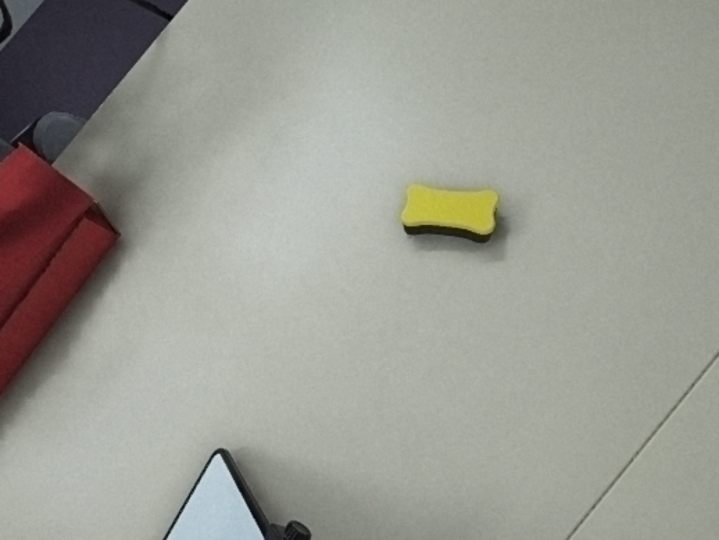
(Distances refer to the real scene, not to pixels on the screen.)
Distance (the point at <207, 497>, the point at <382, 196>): 28cm.
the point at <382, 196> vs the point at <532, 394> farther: The point at <382, 196>.
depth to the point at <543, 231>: 34cm.
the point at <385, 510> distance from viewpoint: 29cm.
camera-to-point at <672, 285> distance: 31cm.
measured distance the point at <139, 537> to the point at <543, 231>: 41cm.
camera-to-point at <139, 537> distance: 31cm.
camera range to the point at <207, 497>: 28cm.
